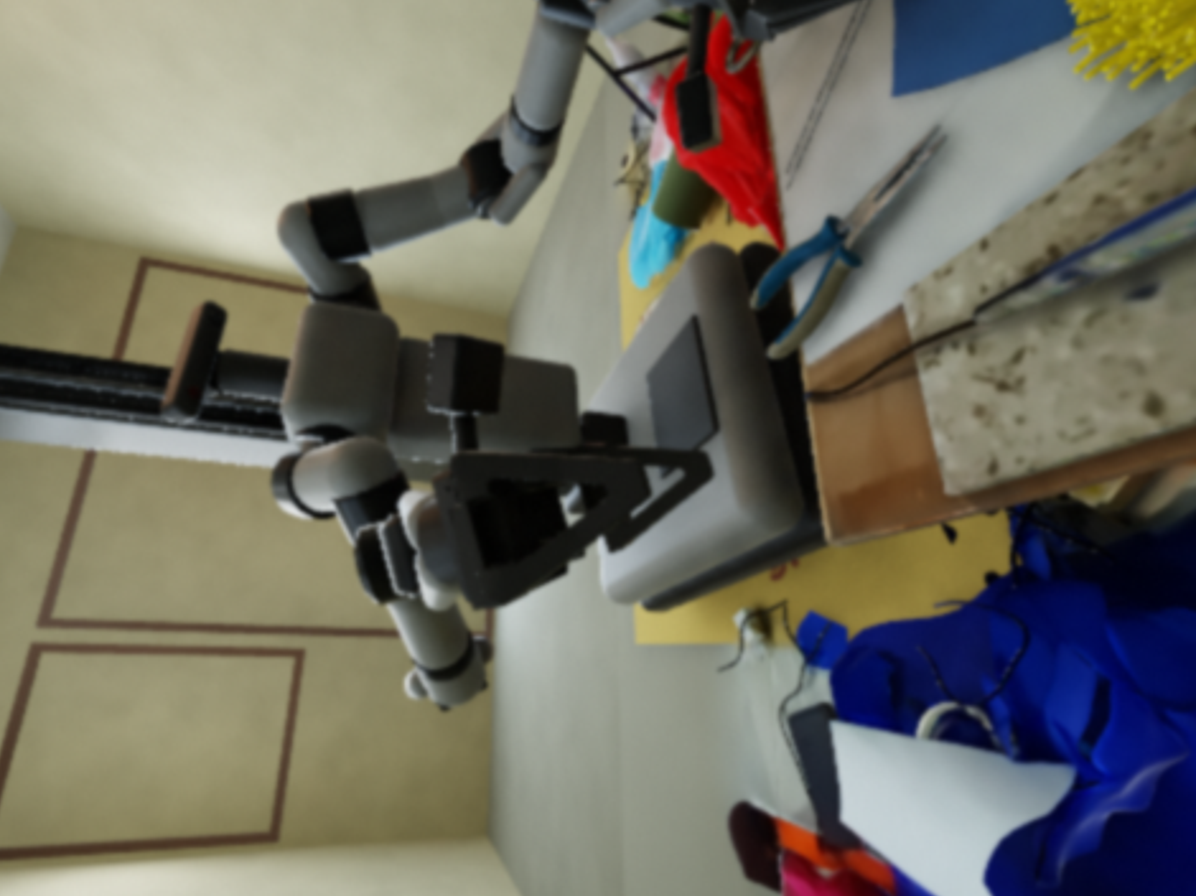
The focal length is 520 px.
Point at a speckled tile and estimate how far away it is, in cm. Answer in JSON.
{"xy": [1011, 390], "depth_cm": 24.4}
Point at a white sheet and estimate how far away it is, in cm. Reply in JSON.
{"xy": [960, 792], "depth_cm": 48.0}
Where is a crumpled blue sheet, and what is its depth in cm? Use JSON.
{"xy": [1136, 754], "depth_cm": 38.0}
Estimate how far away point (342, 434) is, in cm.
65.4
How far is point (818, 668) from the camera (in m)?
0.715
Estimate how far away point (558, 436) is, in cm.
75.3
